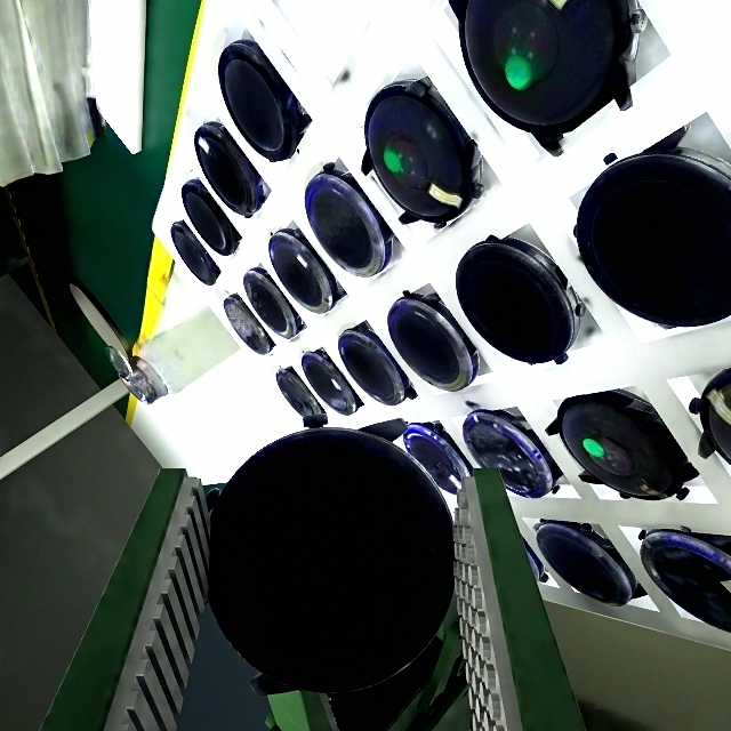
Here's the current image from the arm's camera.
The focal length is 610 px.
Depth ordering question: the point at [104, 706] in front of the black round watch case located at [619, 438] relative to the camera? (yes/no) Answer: yes
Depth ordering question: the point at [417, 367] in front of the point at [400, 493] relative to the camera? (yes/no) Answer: no
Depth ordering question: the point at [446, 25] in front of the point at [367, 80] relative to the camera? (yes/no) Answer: yes
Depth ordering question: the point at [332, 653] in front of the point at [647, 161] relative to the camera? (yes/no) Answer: yes
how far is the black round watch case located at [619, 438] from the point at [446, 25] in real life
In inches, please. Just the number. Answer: 5.8
